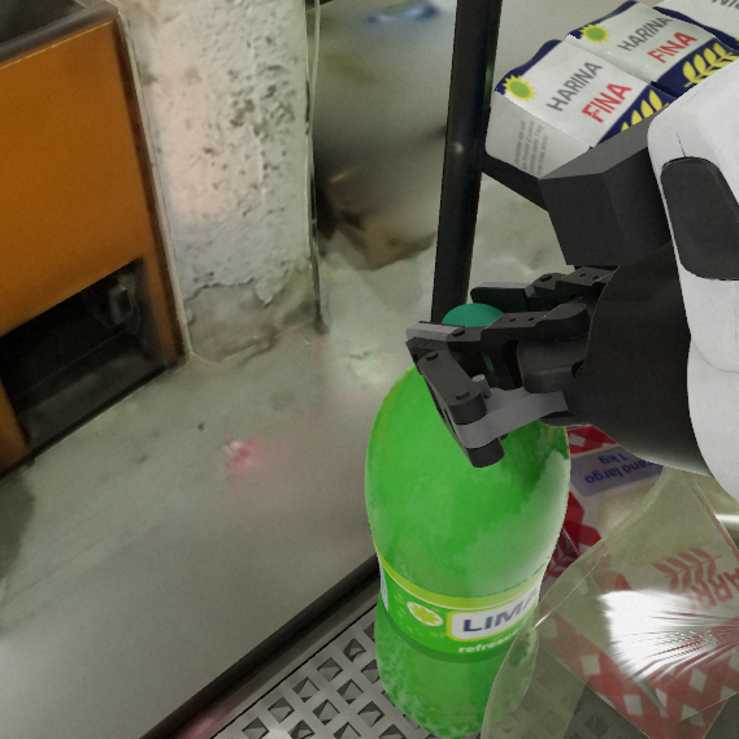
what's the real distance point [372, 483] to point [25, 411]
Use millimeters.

approx 1718 mm

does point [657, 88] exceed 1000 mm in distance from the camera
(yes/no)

No

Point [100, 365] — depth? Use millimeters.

Around 2127 mm.

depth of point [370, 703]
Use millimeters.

It's 695 mm away.

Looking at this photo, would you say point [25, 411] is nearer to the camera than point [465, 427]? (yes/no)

No

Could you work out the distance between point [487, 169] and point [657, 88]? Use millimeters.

~157 mm

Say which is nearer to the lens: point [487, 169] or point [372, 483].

It's point [372, 483].

